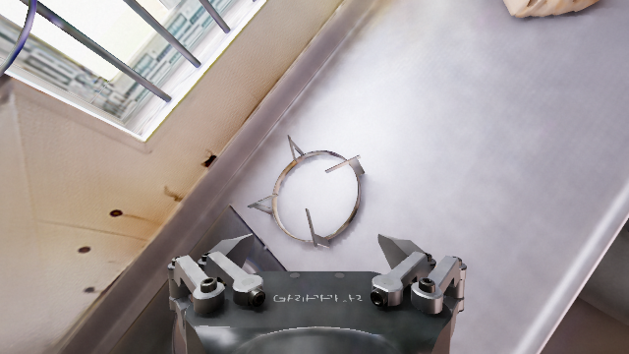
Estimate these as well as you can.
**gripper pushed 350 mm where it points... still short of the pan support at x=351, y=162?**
Nope

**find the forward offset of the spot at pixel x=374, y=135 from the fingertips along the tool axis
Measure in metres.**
0.255 m

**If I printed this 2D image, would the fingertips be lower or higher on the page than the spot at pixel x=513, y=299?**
Higher

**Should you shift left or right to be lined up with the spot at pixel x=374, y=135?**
Right

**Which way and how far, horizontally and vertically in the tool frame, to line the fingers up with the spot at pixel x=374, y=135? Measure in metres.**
0.118 m to the right and 0.107 m up

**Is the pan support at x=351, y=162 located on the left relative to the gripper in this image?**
Nope

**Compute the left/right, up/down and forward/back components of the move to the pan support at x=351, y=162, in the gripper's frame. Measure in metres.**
0.060 m to the right, 0.055 m up and 0.181 m forward

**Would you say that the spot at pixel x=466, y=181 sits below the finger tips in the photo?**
Nope

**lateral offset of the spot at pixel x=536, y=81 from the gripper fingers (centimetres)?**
35.4 cm to the right

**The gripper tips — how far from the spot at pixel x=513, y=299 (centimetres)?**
27.4 cm

